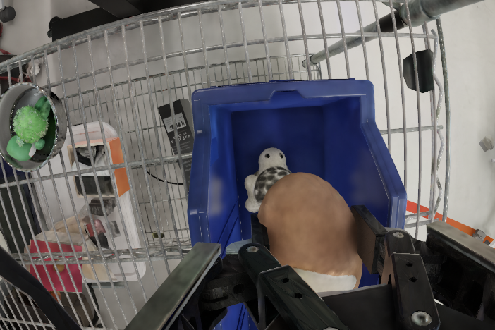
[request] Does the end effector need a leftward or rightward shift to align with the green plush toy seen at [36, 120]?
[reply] Left, as far as I can tell.
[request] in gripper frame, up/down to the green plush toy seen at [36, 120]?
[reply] I'd say 52 mm up.
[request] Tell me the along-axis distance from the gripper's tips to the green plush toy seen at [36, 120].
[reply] I'd say 124 mm.
